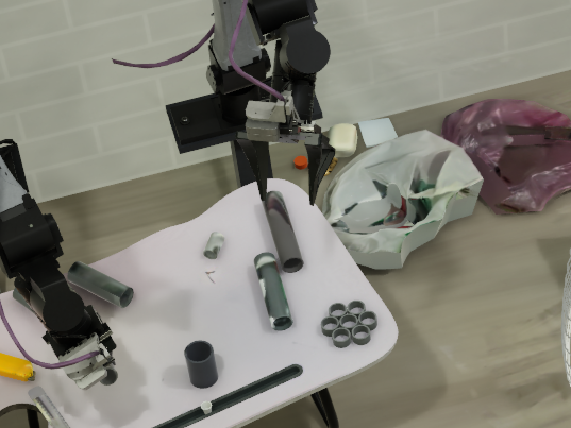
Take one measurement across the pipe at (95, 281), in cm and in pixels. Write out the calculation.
Physical span: about 10.1 cm
Opposite edges: (69, 268), (130, 300)
Span in pixels = sqrt((130 - 69)^2 + (300 - 268)^2) = 69 px
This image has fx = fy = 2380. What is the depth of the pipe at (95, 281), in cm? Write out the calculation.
Distance from the camera = focal length * physical span / span in pixels = 2380 * 10.1 / 69 = 348.4 cm
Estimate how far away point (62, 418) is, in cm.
330.6
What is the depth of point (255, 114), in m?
2.997
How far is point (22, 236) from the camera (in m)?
3.092
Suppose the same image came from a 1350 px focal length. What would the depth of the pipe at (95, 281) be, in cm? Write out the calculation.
Distance from the camera = focal length * physical span / span in pixels = 1350 * 10.1 / 69 = 197.6 cm
